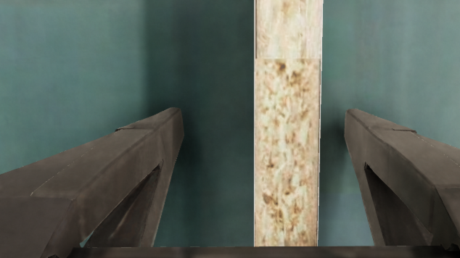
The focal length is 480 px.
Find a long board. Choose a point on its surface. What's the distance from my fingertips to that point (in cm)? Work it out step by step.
Where the fingertips would meet: pixel (265, 115), depth ≈ 16.4 cm
Long board: pixel (282, 193), depth ≈ 12.1 cm
Forward = object depth − fingertip depth = 12.1 − 16.4 = -4.3 cm
Right of the fingertips ≈ 0.4 cm
Down from the fingertips ≈ 2.3 cm
Total distance = √(forward² + right² + down²) = √((-4.3)² + 0.4² + 2.3²) = 4.9 cm
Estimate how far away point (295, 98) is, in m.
0.118
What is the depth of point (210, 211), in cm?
17.6
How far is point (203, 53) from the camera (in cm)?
16.8
